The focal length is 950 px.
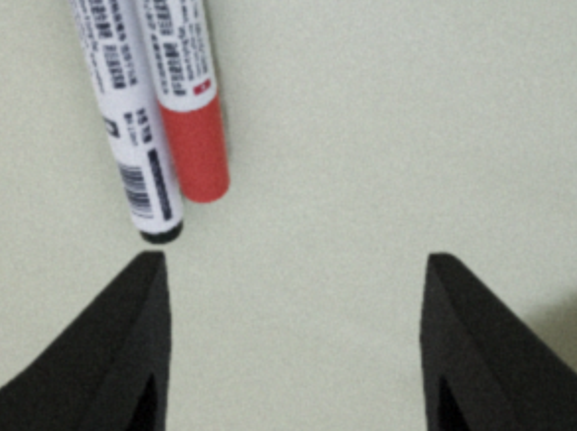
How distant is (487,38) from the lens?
0.777 ft

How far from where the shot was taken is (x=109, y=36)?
0.736ft

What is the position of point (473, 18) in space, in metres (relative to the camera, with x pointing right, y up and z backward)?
(0.045, 0.048, -0.233)

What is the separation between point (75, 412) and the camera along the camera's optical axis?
76 millimetres

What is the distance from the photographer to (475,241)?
29.7 cm

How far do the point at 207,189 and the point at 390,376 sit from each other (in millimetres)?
131

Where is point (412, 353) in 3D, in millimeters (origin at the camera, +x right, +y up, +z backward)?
(44, -49, -346)

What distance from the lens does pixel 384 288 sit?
31.8 cm

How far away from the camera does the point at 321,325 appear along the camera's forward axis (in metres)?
0.337

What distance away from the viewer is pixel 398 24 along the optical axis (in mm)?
236

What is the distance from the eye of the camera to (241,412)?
38.7 cm

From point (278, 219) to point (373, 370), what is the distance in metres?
0.090

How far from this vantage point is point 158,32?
0.222m

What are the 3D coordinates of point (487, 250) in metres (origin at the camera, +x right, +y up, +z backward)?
(0.062, -0.011, -0.300)
